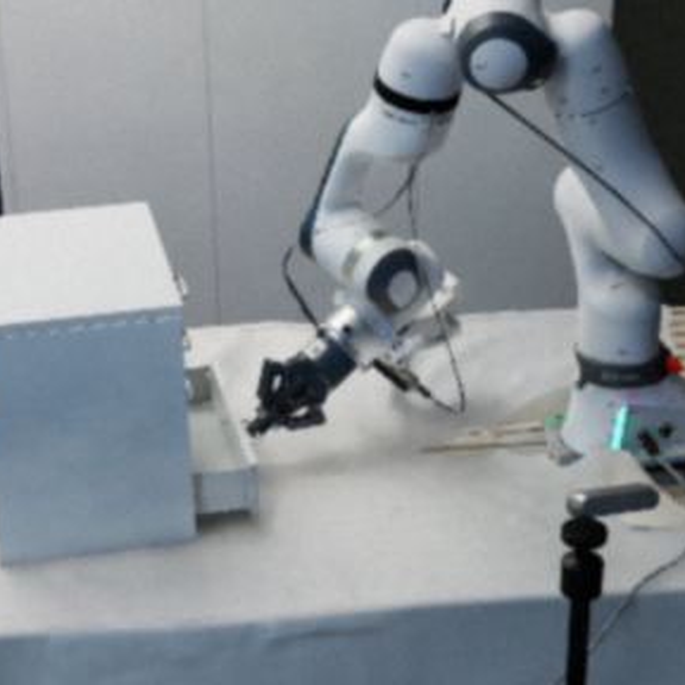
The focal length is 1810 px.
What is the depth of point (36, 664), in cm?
222.6
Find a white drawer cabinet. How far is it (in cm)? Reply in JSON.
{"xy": [70, 410], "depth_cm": 225.6}
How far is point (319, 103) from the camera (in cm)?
341.7
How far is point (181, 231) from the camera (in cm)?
350.9
